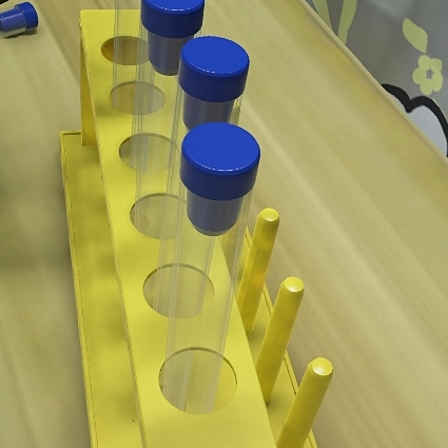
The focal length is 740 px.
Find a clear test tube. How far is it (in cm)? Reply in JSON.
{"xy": [207, 259], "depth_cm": 16.2}
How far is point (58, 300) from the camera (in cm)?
32.3
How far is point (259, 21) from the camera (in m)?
0.501
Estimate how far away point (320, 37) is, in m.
0.499
